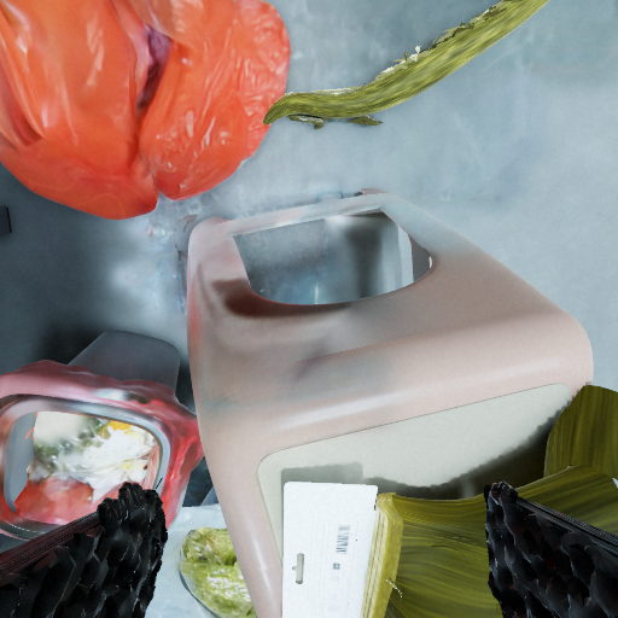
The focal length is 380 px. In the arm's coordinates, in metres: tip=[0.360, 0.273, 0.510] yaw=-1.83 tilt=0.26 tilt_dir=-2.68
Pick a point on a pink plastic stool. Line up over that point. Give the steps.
Pink plastic stool: at (289, 400)
Going straight down, the gripper lands at: (249, 210)
Offset right in the image ~ 0.008 m
Offset up in the image ~ -0.057 m
Image right, in the arm's axes = (cos(yaw), sin(yaw)) = (cos(-1.83), sin(-1.83)) = (-0.256, -0.967)
Image up, in the arm's axes = (-sin(yaw), cos(yaw)) = (0.967, -0.256)
Move = offset right * image right + offset up * image up = 0.008 * (-0.256, -0.967) + (-0.057) * (0.967, -0.256) = (-0.057, 0.007) m
Goal = tip + move = (0.360, 0.273) + (-0.057, 0.007) = (0.303, 0.280) m
Length of the move = sqrt((-0.057)**2 + 0.007**2) = 0.057 m
Lined up before the move (within 0.02 m)? 0.057 >= 0.02, so no
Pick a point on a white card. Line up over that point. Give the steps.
White card: at (330, 526)
Going straight down, the gripper lands at: (249, 210)
Offset right in the image ~ 0.027 m
Offset up in the image ~ -0.134 m
Image right, in the arm's axes = (cos(yaw), sin(yaw)) = (cos(-1.83), sin(-1.83)) = (-0.256, -0.967)
Image up, in the arm's axes = (-sin(yaw), cos(yaw)) = (0.967, -0.256)
Move = offset right * image right + offset up * image up = 0.027 * (-0.256, -0.967) + (-0.134) * (0.967, -0.256) = (-0.136, 0.008) m
Goal = tip + move = (0.360, 0.273) + (-0.136, 0.008) = (0.224, 0.281) m
Length of the move = sqrt((-0.136)**2 + 0.008**2) = 0.136 m
Lined up before the move (within 0.02 m)? 0.136 >= 0.02, so no
